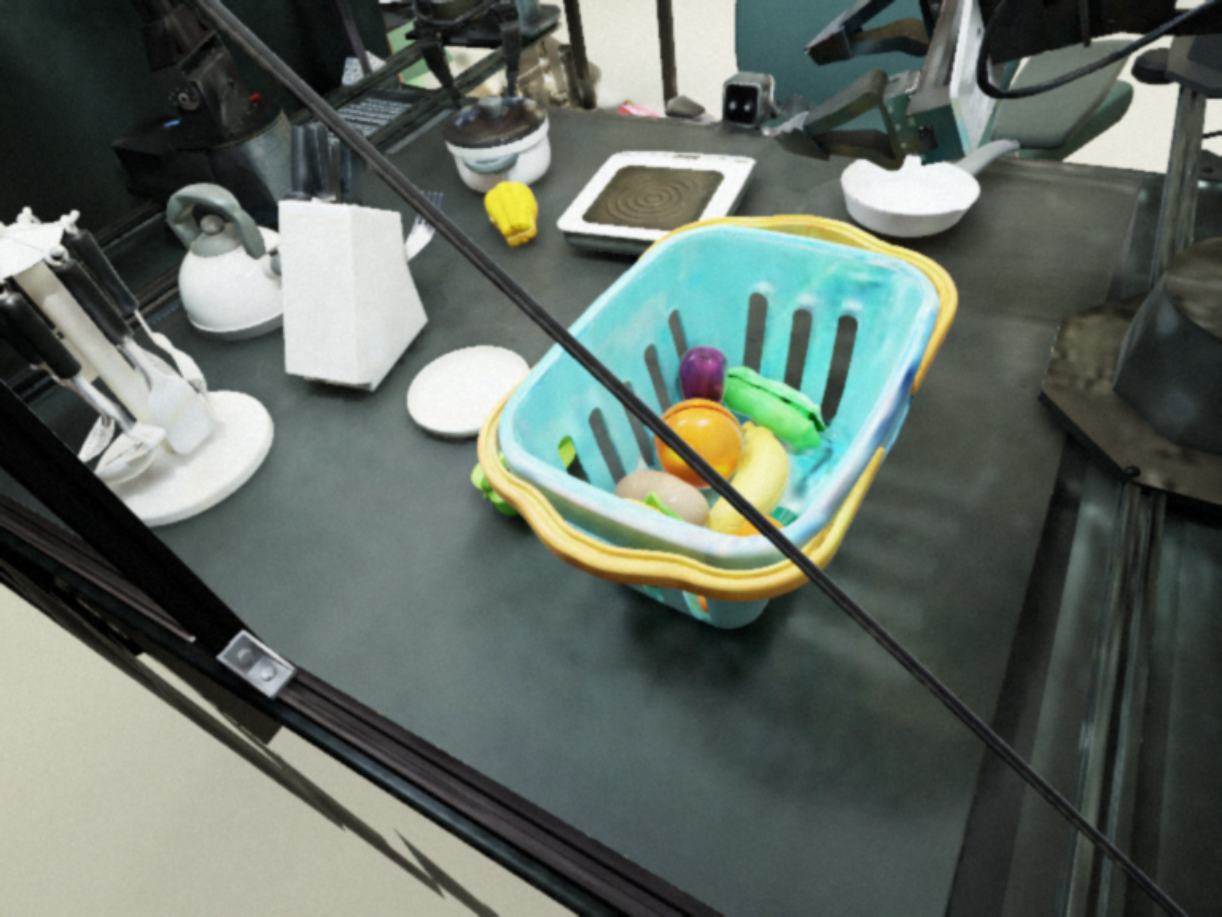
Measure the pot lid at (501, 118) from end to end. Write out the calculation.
Real span ≈ 11.3 cm
Edges: (444, 137), (541, 105)
Span in the image = √((541 - 444)² + (137 - 105)²) = 102 px
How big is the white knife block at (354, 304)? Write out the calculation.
Real span ≈ 13.9 cm
Edges: (350, 205), (358, 388)
Span in the image = √((358 - 350)² + (388 - 205)²) = 183 px
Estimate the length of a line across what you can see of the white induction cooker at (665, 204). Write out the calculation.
Real span ≈ 15.8 cm
Edges: (574, 199), (736, 208)
Span in the image = √((736 - 574)² + (208 - 199)²) = 162 px
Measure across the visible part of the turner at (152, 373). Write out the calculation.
Real span ≈ 15.2 cm
Edges: (77, 261), (199, 442)
Span in the image = √((199 - 77)² + (442 - 261)²) = 218 px
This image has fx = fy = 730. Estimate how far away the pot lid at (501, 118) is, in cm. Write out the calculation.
Depth = focal length × real span / span in the image = 730 × 11.3 / 102 = 80.9 cm
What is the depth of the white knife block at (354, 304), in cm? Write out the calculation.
Depth = focal length × real span / span in the image = 730 × 13.9 / 183 = 55.4 cm
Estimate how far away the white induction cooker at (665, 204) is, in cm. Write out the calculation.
Depth = focal length × real span / span in the image = 730 × 15.8 / 162 = 71.2 cm
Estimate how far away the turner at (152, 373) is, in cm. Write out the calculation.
Depth = focal length × real span / span in the image = 730 × 15.2 / 218 = 50.9 cm
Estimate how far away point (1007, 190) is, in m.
0.689
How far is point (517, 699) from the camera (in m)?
0.414
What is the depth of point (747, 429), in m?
0.506
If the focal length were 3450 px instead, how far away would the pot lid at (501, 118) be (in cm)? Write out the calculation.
Depth = focal length × real span / span in the image = 3450 × 11.3 / 102 = 382.2 cm
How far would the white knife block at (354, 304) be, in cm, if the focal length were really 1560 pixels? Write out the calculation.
Depth = focal length × real span / span in the image = 1560 × 13.9 / 183 = 118.5 cm
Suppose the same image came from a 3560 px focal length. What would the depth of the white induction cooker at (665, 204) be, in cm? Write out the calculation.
Depth = focal length × real span / span in the image = 3560 × 15.8 / 162 = 347.2 cm
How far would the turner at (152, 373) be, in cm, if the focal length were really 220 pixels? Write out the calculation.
Depth = focal length × real span / span in the image = 220 × 15.2 / 218 = 15.3 cm
